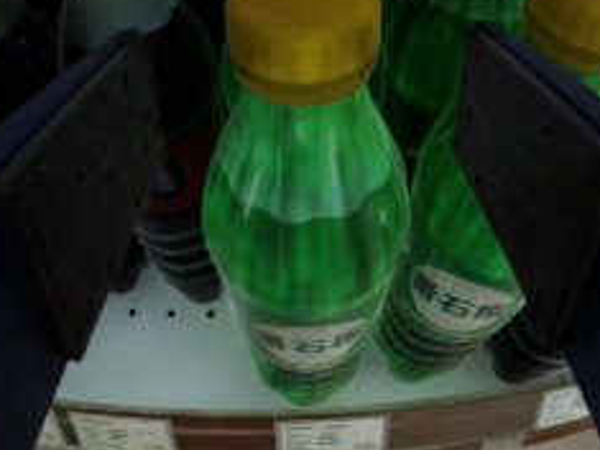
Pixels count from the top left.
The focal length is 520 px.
depth to the small green bottle near (305, 239) = 11.6 cm
depth to the surface at (368, 254) = 12.5 cm
depth to the surface at (496, 297) = 16.1 cm
depth to the surface at (514, 338) = 23.9 cm
depth to the surface at (118, 167) = 7.0 cm
depth to the surface at (343, 26) = 7.9 cm
depth at the surface at (348, 300) = 13.6 cm
